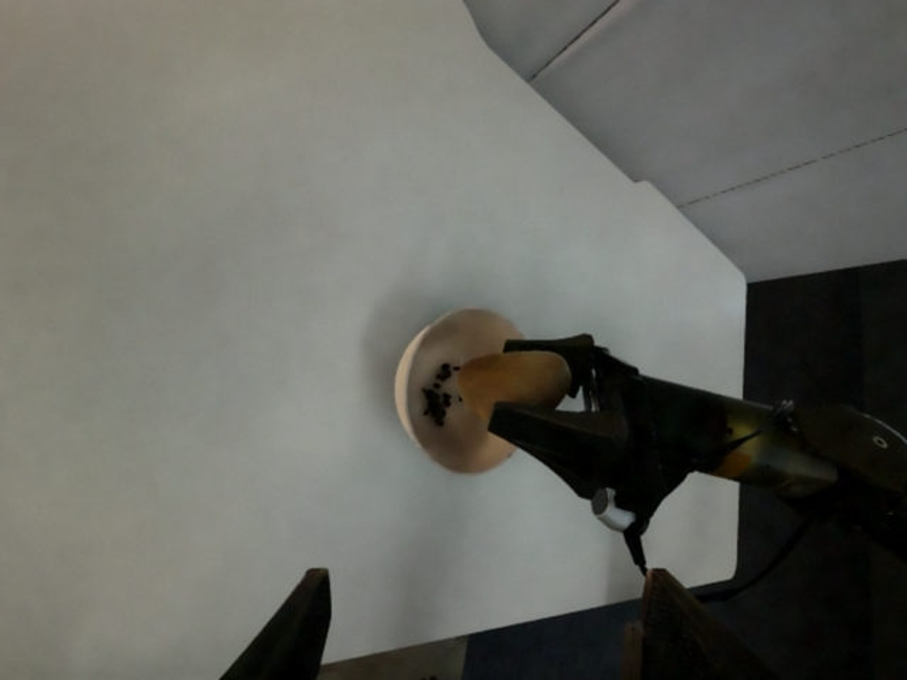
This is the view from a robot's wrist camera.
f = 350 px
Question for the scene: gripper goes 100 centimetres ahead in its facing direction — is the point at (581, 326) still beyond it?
no
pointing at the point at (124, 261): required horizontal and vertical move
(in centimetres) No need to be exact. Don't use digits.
left twenty-three centimetres / up nine centimetres
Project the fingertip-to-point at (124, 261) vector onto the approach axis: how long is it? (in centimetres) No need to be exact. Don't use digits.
sixteen centimetres
